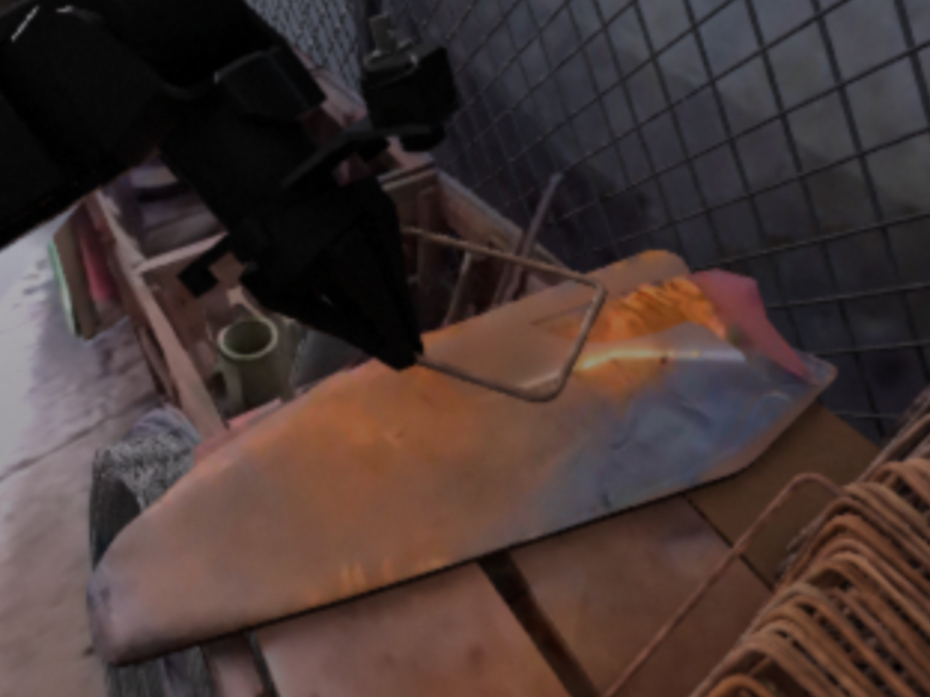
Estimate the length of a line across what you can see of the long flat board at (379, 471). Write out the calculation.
Physical size ≈ 56.1 cm
Endpoints: (101, 561), (741, 356)
Size in the image = √((741 − 101)² + (561 − 356)²) = 672 px
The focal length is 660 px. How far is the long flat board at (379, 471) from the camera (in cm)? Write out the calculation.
Depth = focal length × physical size / size in the image = 660 × 56.1 / 672 = 55.1 cm
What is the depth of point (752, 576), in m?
0.490
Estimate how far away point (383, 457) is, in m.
0.545
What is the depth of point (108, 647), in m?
0.435
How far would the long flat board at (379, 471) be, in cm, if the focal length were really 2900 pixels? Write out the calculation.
Depth = focal length × physical size / size in the image = 2900 × 56.1 / 672 = 242.1 cm
